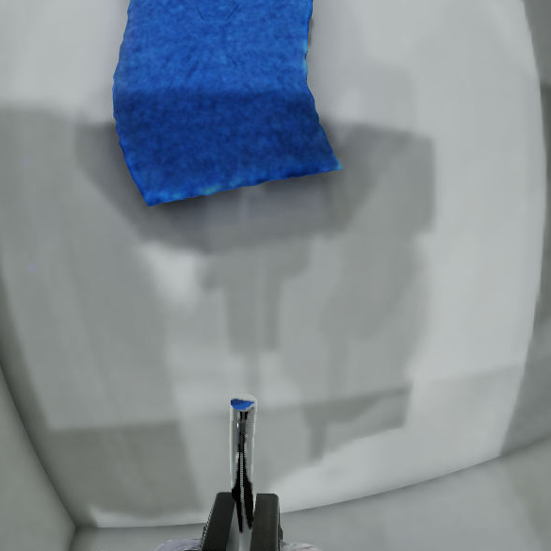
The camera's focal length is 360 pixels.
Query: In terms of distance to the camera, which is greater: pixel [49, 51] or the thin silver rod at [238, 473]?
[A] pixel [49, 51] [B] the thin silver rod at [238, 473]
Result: [A]
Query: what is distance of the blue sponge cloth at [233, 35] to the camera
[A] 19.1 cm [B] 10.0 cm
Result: [B]
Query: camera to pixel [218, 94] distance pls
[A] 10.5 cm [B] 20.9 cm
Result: [A]
